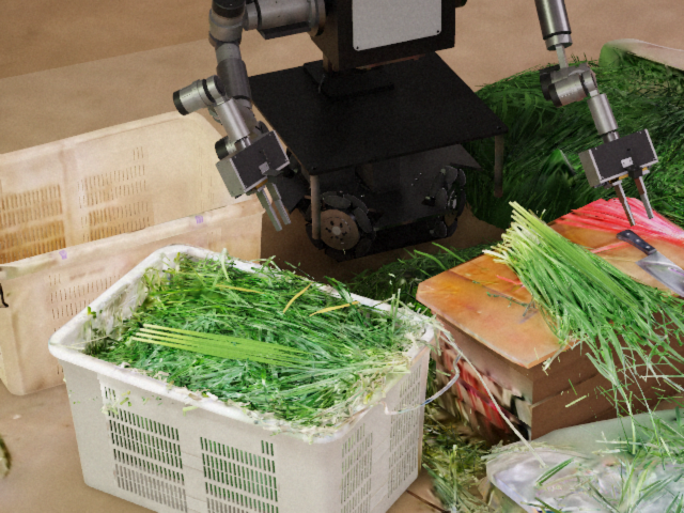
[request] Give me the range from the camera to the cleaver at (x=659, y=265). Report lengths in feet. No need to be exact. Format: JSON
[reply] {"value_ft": 16}
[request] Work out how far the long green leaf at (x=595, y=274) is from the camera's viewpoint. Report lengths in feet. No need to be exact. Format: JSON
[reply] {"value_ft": 15}
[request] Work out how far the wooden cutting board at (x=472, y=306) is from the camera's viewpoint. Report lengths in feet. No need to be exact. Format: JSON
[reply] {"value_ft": 15}
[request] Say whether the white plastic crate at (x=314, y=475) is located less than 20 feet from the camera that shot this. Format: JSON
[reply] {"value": true}
